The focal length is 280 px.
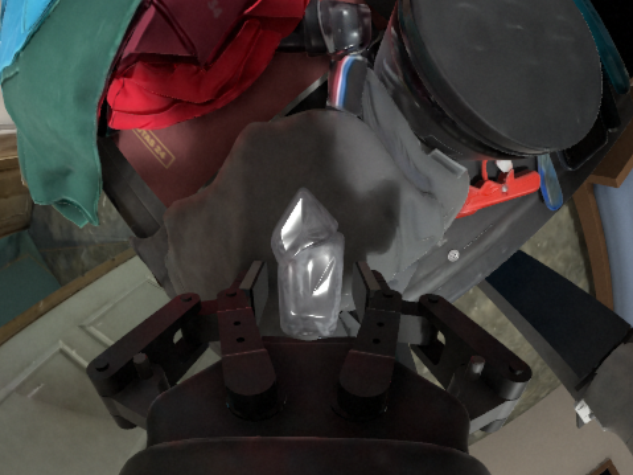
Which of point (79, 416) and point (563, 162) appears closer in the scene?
point (563, 162)

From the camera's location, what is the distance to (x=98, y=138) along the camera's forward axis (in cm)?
22.3

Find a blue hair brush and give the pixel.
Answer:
[547,177]

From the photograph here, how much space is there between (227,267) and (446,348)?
4.81 inches

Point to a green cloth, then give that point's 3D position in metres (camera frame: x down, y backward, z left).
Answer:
[69, 57], at (-0.111, -0.096, 0.150)

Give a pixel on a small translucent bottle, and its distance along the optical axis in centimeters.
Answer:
[319, 285], 14.9 centimeters

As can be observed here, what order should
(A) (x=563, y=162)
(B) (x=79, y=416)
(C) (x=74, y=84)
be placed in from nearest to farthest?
(C) (x=74, y=84), (A) (x=563, y=162), (B) (x=79, y=416)

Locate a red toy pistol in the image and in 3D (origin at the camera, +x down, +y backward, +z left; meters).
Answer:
[485, 187], at (-0.041, -0.197, -0.139)

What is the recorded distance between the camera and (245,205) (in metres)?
0.15

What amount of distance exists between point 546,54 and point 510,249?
0.20 meters

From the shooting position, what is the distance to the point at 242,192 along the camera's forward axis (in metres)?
0.15

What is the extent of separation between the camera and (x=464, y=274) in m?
0.24

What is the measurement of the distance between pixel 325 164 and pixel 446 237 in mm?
137

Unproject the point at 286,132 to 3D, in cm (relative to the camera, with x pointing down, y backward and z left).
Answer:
(-6.0, -15.2, 1.7)

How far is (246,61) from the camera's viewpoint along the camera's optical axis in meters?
0.16

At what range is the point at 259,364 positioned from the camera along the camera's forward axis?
61 millimetres

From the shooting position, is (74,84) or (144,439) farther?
(144,439)

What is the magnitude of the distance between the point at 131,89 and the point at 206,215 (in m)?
0.11

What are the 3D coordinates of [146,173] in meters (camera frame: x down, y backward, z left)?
(-0.055, -0.202, 0.145)

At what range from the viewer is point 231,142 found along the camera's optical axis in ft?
0.63

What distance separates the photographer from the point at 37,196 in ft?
0.62
